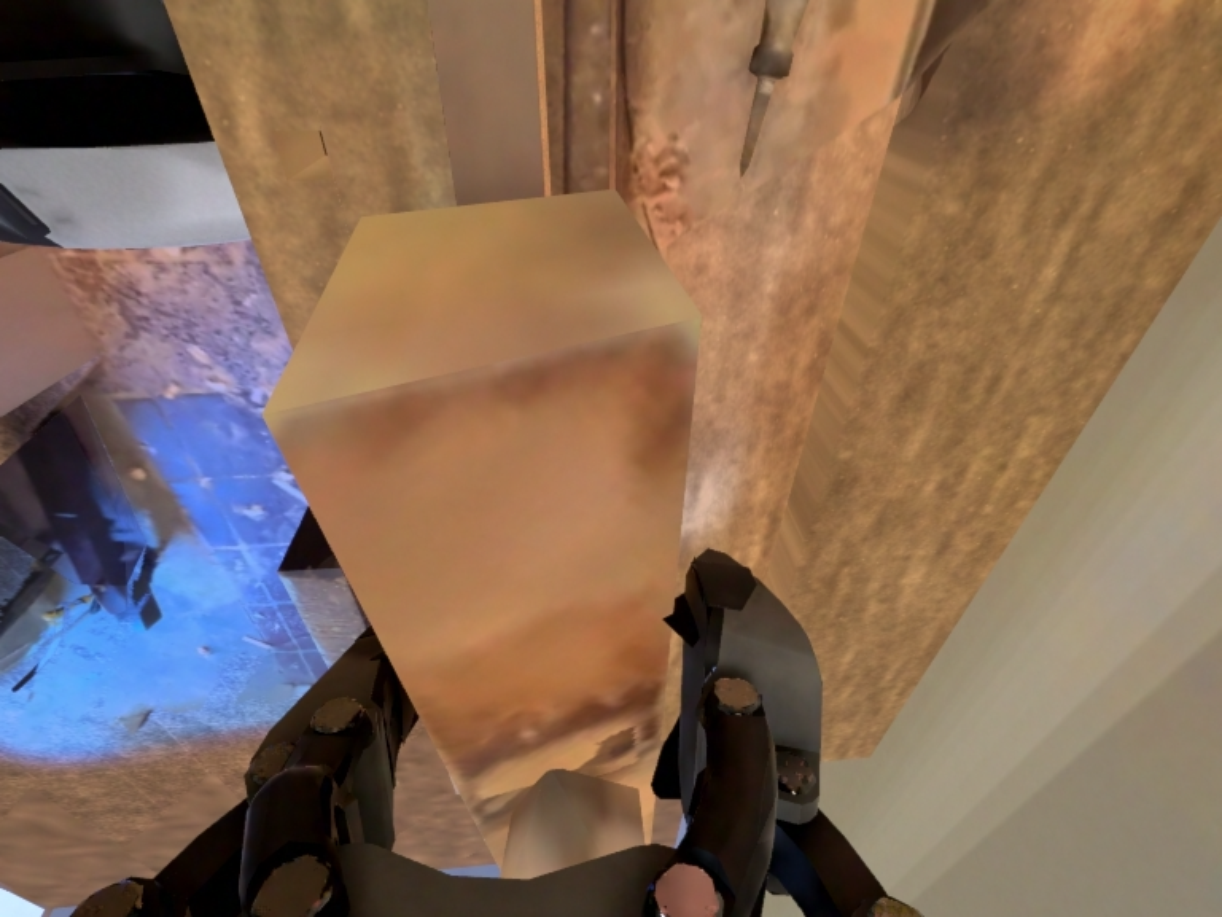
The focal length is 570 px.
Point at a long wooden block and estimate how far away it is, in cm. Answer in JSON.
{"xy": [538, 378], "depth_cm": 6.8}
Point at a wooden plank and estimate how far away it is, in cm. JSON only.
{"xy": [494, 155], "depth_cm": 11.5}
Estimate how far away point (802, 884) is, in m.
0.087
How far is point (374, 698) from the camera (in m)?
0.107
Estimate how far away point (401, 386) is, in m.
0.064
